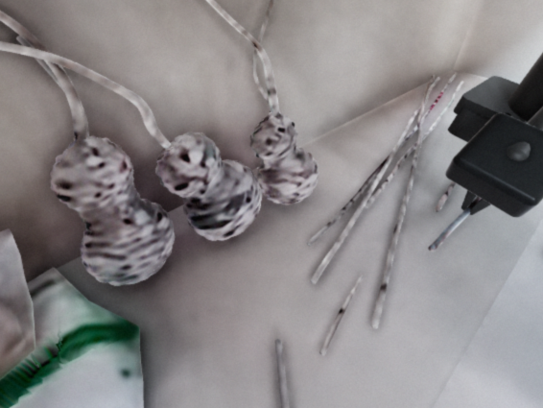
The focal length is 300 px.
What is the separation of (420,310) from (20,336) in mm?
264

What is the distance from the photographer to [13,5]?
14.6cm

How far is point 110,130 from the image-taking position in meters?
0.218

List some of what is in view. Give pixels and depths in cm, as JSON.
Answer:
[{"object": "rolled paper strip", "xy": [330, 252], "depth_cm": 26.2}, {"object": "thin grey rod", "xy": [454, 223], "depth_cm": 27.1}, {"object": "woven gourd", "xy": [123, 223], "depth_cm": 20.7}]

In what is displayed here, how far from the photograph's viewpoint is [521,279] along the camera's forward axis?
0.256 metres

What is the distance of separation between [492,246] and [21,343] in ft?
1.183

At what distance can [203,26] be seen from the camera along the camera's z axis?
0.223 m

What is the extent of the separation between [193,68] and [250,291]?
0.188 m

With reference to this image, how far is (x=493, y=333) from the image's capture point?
224 mm

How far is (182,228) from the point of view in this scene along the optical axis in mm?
288

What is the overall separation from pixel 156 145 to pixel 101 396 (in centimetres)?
17.9

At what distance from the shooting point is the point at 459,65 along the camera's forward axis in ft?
1.998

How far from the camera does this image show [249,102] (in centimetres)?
29.8

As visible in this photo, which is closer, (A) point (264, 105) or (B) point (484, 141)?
(B) point (484, 141)

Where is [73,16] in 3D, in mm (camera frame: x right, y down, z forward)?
(-122, -115, 165)

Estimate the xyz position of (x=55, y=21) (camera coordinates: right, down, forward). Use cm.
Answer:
(-13.0, -10.9, 16.1)

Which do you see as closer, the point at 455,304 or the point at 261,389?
the point at 261,389

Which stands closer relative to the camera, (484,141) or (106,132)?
(484,141)
